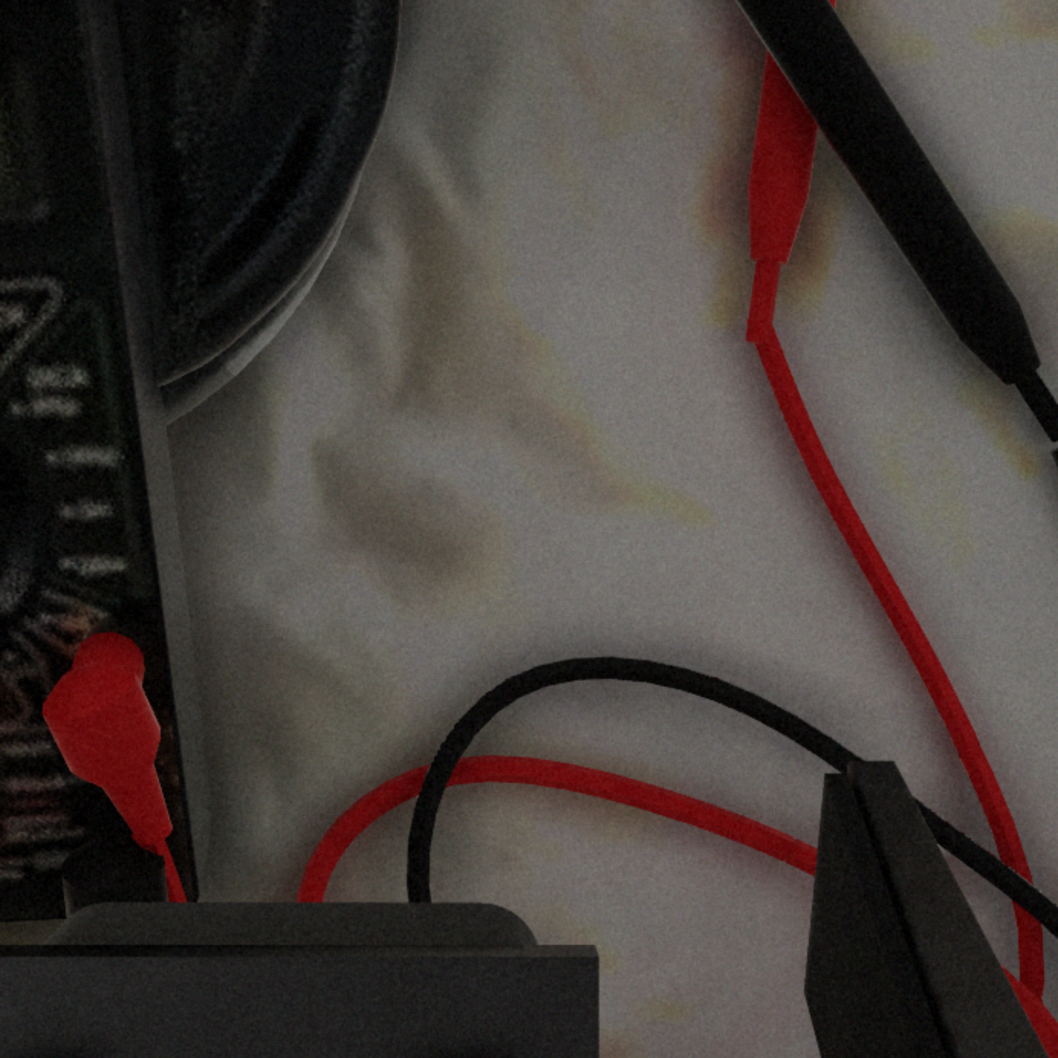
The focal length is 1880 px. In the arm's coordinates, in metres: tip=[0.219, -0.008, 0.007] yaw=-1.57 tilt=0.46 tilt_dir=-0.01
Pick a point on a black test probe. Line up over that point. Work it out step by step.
Black test probe: at (930, 211)
Where the gripper would land: (396, 767)
Error right in the image ≈ 0.074 m
Error up in the image ≈ 0.078 m
Image right, in the arm's axes = (cos(yaw), sin(yaw)) = (cos(-1.57), sin(-1.57)) = (0.001, -1.000)
Image up, in the arm's axes = (-sin(yaw), cos(yaw)) = (1.000, 0.001)
Move = error right * image right + error up * image up = 0.074 * (0.001, -1.000) + 0.078 * (1.000, 0.001) = (0.078, -0.074) m
Target = tip + move = (0.219, -0.008) + (0.078, -0.074) = (0.297, -0.082) m
Length of the move = sqrt(0.078^2 + (-0.074)^2) = 0.108 m
Lined up before the move (within 0.02 m)? 0.108 >= 0.02, so no
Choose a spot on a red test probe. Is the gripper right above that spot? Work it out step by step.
Red test probe: at (775, 173)
Where the gripper would land: (396, 767)
Error right in the image ≈ 0.054 m
Error up in the image ≈ 0.085 m
Image right, in the arm's axes = (cos(yaw), sin(yaw)) = (cos(-1.57), sin(-1.57)) = (0.001, -1.000)
Image up, in the arm's axes = (-sin(yaw), cos(yaw)) = (1.000, 0.001)
Move = error right * image right + error up * image up = 0.054 * (0.001, -1.000) + 0.085 * (1.000, 0.001) = (0.085, -0.054) m
Target = tip + move = (0.219, -0.008) + (0.085, -0.054) = (0.304, -0.062) m
Length of the move = sqrt(0.085^2 + (-0.054)^2) = 0.101 m
Lined up (within 0.02 m)? 0.101 >= 0.02, so no
